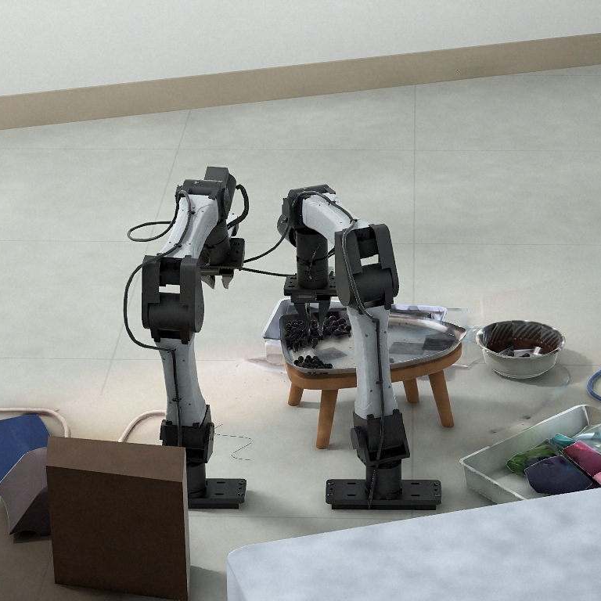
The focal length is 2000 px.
- i wonder if the steel bowl at 498,340 is wider than 0.2 m
[1] No [2] Yes
- 1
